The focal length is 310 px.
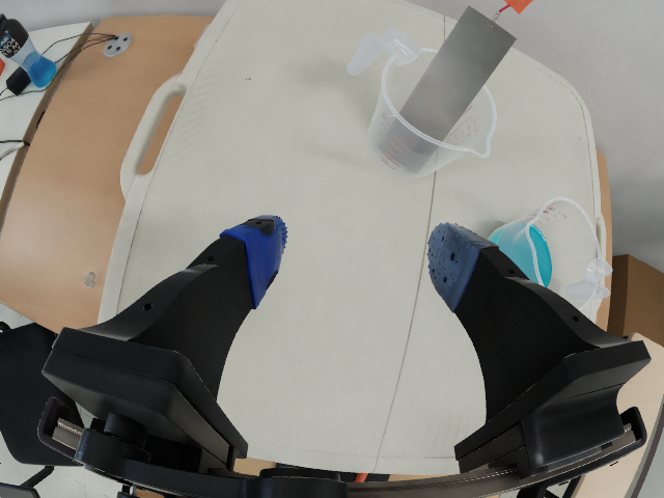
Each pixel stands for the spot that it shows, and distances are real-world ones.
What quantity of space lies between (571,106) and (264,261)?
0.494 metres

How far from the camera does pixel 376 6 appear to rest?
12.09 inches

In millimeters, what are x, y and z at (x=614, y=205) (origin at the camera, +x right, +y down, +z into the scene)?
(1136, -173, 894)

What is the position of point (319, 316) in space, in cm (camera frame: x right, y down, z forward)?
(-1.0, 5.5, 24.8)

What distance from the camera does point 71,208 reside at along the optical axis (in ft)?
1.397

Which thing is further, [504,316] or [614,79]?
[614,79]

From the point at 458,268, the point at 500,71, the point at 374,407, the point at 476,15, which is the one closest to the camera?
the point at 458,268

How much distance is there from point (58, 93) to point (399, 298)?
785 millimetres

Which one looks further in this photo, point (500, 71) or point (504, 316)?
point (500, 71)

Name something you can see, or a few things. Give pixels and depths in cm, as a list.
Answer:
- metal plate (460, 56): 19.6 cm

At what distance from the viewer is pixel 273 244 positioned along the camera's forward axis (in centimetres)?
10.3

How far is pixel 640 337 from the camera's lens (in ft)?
1.968

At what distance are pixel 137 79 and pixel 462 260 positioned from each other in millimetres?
663

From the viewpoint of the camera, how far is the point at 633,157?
0.600 metres

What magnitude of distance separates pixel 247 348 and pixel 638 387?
45.15 inches

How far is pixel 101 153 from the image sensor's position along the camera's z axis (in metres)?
0.447

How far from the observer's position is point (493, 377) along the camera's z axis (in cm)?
8.4

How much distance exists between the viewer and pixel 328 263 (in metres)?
0.256
